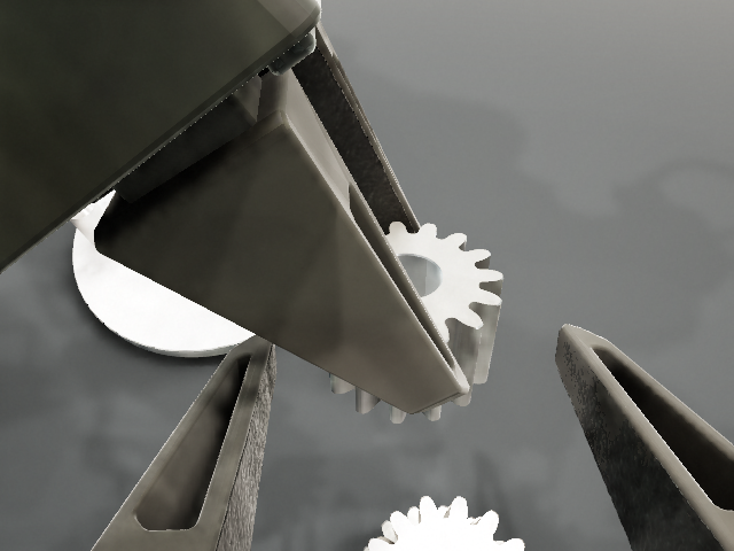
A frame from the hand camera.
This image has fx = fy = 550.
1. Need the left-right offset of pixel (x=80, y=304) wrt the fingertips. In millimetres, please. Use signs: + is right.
-146
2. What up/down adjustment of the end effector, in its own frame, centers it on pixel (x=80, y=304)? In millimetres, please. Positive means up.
-72
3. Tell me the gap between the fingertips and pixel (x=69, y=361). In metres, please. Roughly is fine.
0.20
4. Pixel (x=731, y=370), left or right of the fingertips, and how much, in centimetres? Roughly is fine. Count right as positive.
+14
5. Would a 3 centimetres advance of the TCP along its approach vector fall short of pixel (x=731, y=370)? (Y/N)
Y
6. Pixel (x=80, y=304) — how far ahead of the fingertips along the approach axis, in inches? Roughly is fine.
5
